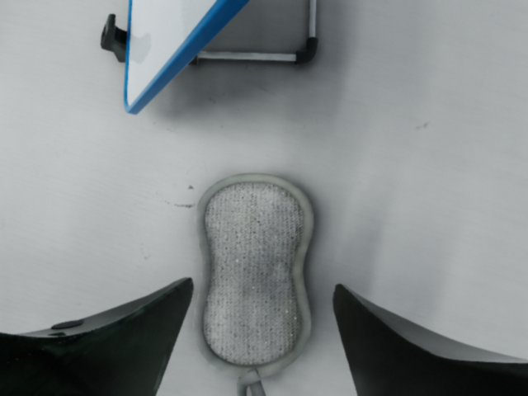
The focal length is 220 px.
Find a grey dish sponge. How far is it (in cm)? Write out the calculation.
Pixel: (262, 235)
Endpoints: (251, 392), (254, 173)
Span in pixels = sqrt((254 - 251)^2 + (392 - 173)^2) = 219 px
Real span: about 16.8 cm
Distance from the camera = focal length * real span / span in pixels = 220 * 16.8 / 219 = 16.9 cm
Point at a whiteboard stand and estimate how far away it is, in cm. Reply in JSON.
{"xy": [308, 52], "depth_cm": 18.3}
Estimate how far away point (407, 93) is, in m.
0.191
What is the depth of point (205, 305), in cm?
17.5
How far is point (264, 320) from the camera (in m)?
0.172
